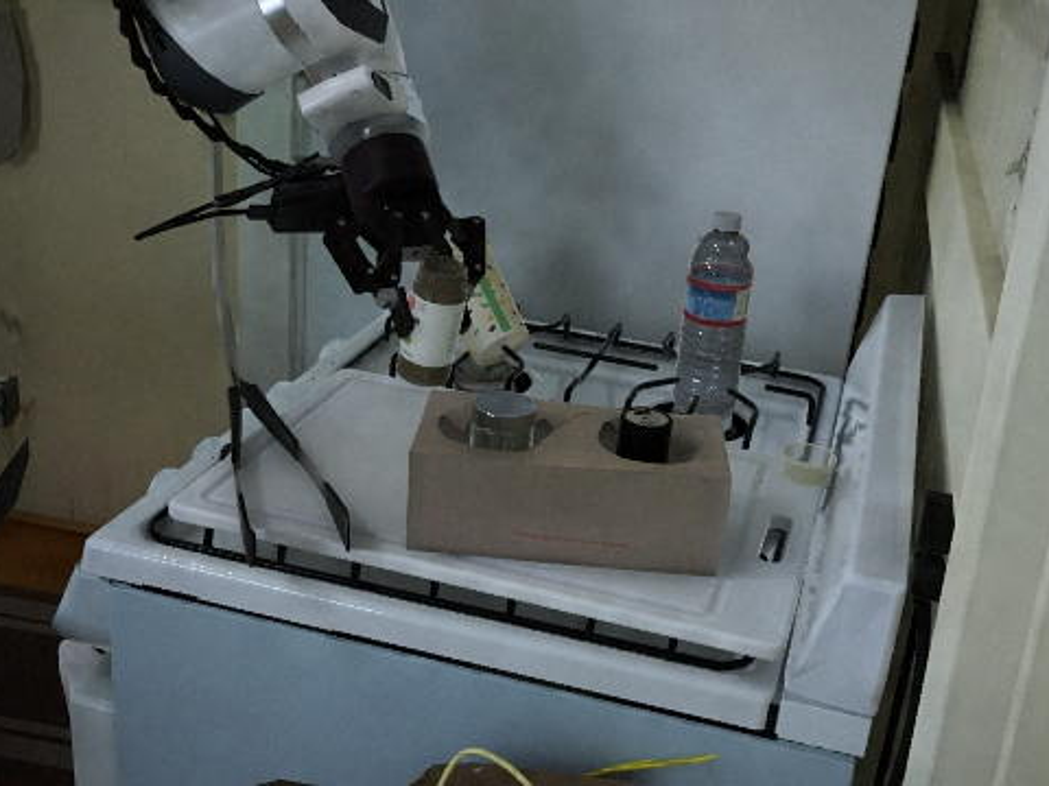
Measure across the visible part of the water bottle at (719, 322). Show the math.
Real span ≈ 6.3 cm
Opposite edges: (682, 318), (747, 326)
Apparent span = √((747 - 682)² + (326 - 318)²) = 65 px
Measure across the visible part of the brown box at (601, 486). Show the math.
Real span ≈ 21.5 cm
Opposite edges: (409, 468), (729, 498)
Apparent span = √((729 - 409)² + (498 - 468)²) = 321 px
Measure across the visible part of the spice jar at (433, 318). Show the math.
Real span ≈ 10.8 cm
Opposite edges: (420, 386), (446, 255)
Apparent span = √((446 - 420)² + (386 - 255)²) = 134 px
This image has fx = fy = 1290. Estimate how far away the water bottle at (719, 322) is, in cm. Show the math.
Distance from the camera = focal length × real span / apparent span = 1290 × 6.3 / 65 = 125.0 cm
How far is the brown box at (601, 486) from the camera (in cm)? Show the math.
Distance from the camera = focal length × real span / apparent span = 1290 × 21.5 / 321 = 86.4 cm
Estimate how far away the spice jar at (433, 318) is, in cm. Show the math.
Distance from the camera = focal length × real span / apparent span = 1290 × 10.8 / 134 = 104.0 cm
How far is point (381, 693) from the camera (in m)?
0.913
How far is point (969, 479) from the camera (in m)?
0.633
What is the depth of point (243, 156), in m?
1.109
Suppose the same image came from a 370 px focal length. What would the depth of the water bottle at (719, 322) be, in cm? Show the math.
Distance from the camera = focal length × real span / apparent span = 370 × 6.3 / 65 = 35.9 cm
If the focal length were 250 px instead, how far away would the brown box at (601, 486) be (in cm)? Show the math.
Distance from the camera = focal length × real span / apparent span = 250 × 21.5 / 321 = 16.7 cm
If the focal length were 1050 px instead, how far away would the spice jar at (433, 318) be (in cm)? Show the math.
Distance from the camera = focal length × real span / apparent span = 1050 × 10.8 / 134 = 84.6 cm
